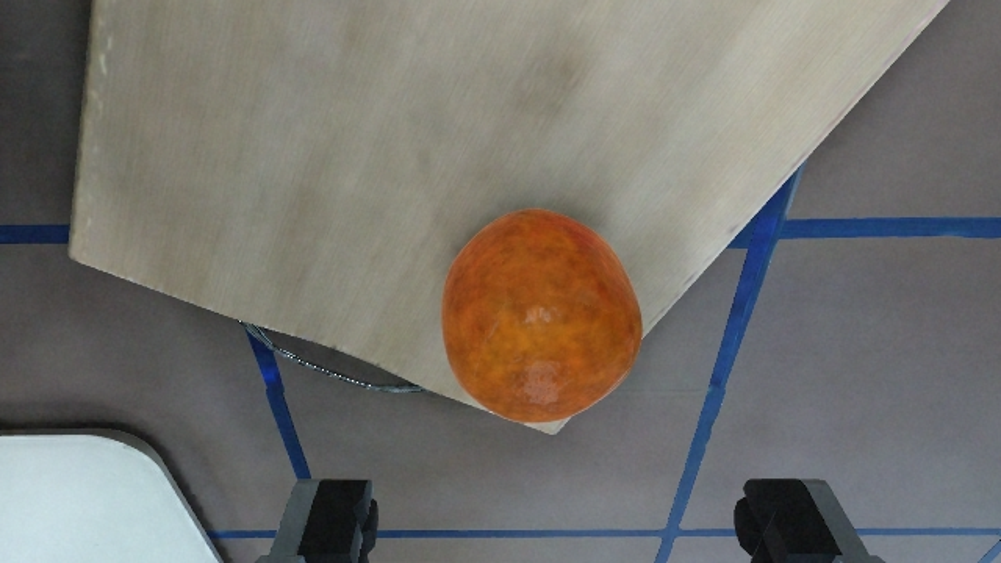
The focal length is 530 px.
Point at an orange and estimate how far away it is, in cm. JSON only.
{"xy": [566, 291], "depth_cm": 16.2}
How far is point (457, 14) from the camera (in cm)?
17.2
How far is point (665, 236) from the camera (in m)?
0.219
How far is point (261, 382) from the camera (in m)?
0.289
